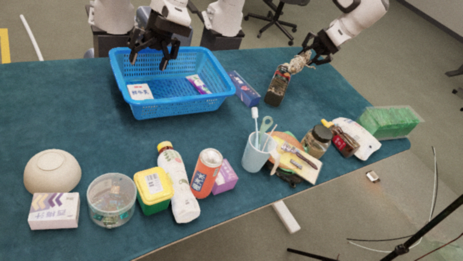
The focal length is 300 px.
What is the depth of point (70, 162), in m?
0.693
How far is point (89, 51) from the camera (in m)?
1.618
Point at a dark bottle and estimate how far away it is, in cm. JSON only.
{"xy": [276, 99], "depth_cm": 110.2}
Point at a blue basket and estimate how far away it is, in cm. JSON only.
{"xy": [138, 105], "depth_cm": 80.5}
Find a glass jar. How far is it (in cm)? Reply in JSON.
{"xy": [318, 147], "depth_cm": 93.9}
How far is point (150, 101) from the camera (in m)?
0.819
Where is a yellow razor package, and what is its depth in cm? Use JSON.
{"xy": [303, 160], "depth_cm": 91.6}
